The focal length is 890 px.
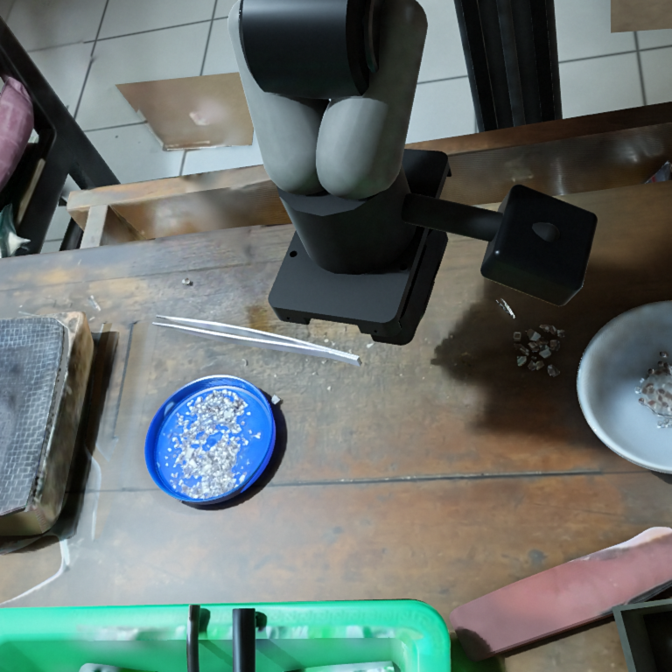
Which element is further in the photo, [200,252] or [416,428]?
[200,252]

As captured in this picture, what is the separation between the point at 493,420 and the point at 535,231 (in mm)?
152

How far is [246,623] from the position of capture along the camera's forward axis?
43.3cm

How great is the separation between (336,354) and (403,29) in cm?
24.3

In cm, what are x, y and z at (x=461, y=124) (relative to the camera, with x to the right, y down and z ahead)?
(24.8, -41.8, 175.1)

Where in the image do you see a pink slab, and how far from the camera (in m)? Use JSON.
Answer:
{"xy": [555, 607], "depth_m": 0.439}

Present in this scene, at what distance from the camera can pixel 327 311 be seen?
409mm

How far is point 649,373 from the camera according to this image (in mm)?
481

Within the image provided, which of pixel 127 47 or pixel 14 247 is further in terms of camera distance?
pixel 127 47

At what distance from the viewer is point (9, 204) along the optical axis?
4.196 feet

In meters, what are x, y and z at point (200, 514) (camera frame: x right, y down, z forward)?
(-0.080, 0.106, 0.524)

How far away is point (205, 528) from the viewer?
519 millimetres

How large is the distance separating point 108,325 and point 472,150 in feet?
0.99

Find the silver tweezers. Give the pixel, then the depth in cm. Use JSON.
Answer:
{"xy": [290, 346], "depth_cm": 55.6}

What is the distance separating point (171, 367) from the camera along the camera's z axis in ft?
1.92

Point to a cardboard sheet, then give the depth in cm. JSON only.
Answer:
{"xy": [210, 108], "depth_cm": 196.8}

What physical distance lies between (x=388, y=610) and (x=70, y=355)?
270mm

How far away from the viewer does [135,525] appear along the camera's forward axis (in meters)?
0.53

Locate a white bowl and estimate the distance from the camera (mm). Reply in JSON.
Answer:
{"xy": [606, 386], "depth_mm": 482}

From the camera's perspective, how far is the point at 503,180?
70.5 cm

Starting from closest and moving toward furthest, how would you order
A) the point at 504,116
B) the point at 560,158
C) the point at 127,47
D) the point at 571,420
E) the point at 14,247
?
the point at 571,420
the point at 560,158
the point at 504,116
the point at 14,247
the point at 127,47

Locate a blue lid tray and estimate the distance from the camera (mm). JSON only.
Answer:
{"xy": [265, 422], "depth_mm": 542}
